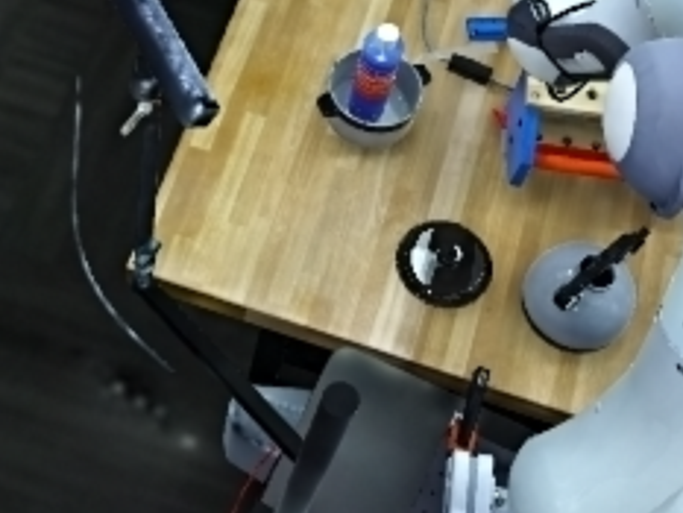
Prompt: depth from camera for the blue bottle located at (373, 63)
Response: 1.54 meters

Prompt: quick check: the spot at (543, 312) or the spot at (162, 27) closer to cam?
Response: the spot at (162, 27)

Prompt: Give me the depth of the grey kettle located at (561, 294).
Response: 1.44 meters

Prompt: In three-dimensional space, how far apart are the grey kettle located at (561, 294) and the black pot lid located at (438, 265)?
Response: 0.18 meters

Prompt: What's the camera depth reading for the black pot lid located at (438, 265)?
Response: 1.55 meters

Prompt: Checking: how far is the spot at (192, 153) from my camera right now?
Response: 1.59 meters

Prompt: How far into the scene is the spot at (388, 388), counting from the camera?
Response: 1.49 meters

